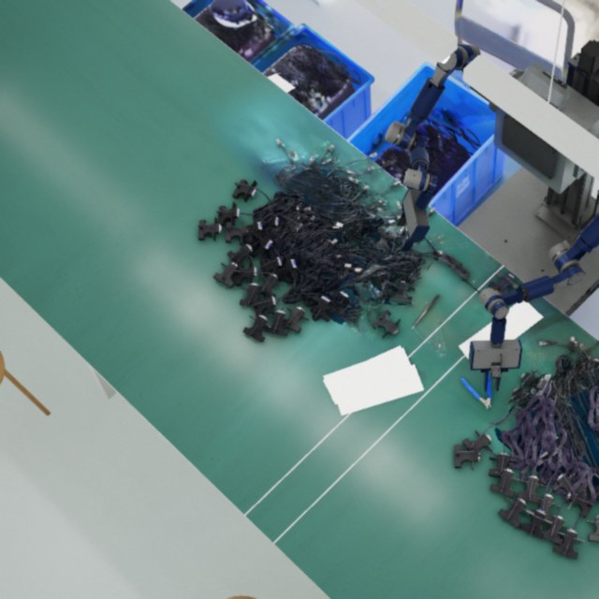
Depth estimate for the white paper sheets at (379, 371), please.
Roughly 4.41 metres
Distance between the surface at (557, 161) and the white paper sheets at (379, 371) please
Roughly 0.87 metres
Given the surface at (542, 522) and the surface at (505, 168), return the one farther from the camera.
The surface at (505, 168)
Estimate the distance from the camera to the surface at (563, 297).
Roughly 4.90 metres
the surface at (458, 186) or the surface at (557, 161) nearer to camera
The surface at (557, 161)
How far is the surface at (505, 168) from the surface at (458, 186)?
Roughly 0.42 metres
